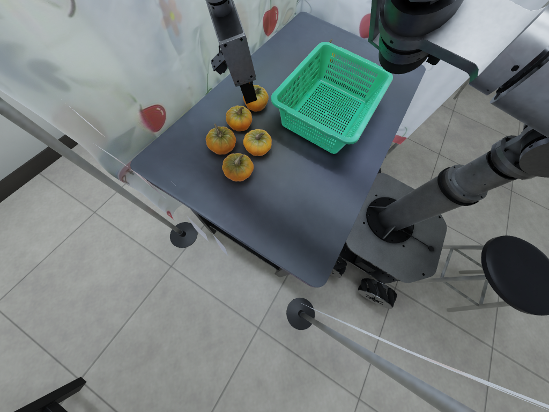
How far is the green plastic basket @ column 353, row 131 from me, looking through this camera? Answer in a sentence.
Relative to the camera, the green plastic basket @ column 353, row 131 sits at a depth of 55.9 centimeters.
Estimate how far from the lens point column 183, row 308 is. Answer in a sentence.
Along the camera's viewing axis, point column 183, row 308 is 106.8 centimeters out.
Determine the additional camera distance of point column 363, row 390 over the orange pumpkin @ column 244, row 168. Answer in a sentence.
The extra depth of point column 363, row 390 over the orange pumpkin @ column 244, row 168 is 49.9 centimeters.
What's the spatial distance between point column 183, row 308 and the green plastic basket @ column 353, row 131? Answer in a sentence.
The green plastic basket @ column 353, row 131 lies at a distance from point column 183, row 308 of about 116.1 centimeters.
